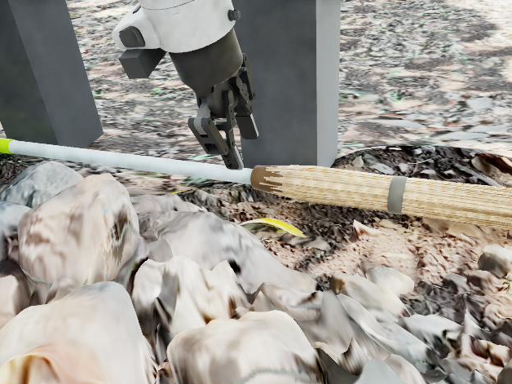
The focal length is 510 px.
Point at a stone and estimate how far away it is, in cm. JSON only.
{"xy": [65, 246], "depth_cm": 46.8}
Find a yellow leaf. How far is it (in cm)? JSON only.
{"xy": [272, 223], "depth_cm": 75.5}
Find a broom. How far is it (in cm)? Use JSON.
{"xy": [408, 198], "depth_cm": 71.0}
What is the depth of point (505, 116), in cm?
149.9
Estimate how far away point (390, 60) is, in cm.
206.8
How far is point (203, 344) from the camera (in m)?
0.34
